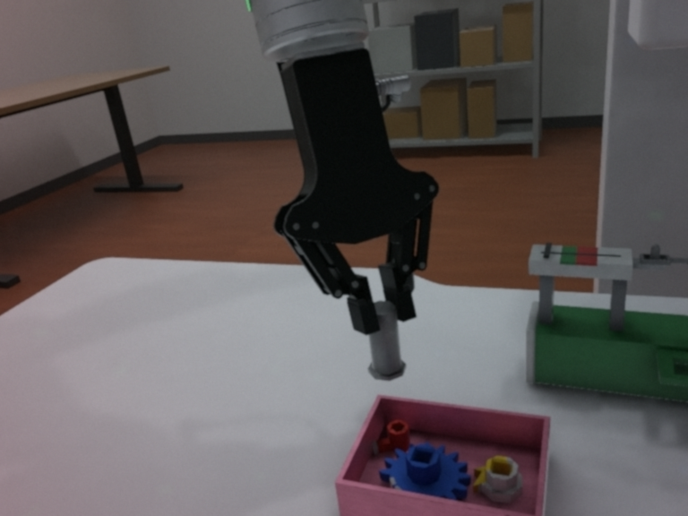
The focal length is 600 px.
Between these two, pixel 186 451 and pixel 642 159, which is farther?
pixel 642 159

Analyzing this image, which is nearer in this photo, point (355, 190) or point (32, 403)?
point (355, 190)

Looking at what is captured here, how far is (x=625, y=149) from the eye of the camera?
805 millimetres

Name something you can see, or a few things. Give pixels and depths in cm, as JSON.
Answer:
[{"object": "ratchet", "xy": [500, 485], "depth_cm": 30.4}, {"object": "green beam", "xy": [633, 355], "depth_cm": 36.1}, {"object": "red hollow cylinder", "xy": [397, 432], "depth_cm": 34.1}]

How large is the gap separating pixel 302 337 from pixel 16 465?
0.216m

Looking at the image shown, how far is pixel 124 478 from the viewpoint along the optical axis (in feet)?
1.182

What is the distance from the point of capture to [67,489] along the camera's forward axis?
1.173 feet

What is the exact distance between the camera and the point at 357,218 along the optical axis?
31.0 cm

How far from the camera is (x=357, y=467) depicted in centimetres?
32.7

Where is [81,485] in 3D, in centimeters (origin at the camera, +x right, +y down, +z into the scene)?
(-15.8, 13.7, 35.9)

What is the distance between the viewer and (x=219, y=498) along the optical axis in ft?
1.105

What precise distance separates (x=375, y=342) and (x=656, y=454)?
0.166 meters

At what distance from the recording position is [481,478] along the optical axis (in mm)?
313

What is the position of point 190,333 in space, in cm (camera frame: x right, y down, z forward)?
(-13.2, 6.5, 51.4)

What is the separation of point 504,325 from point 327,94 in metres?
0.254

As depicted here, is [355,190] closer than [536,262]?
Yes

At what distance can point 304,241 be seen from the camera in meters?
0.303

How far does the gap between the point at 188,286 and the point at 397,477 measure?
35.1cm
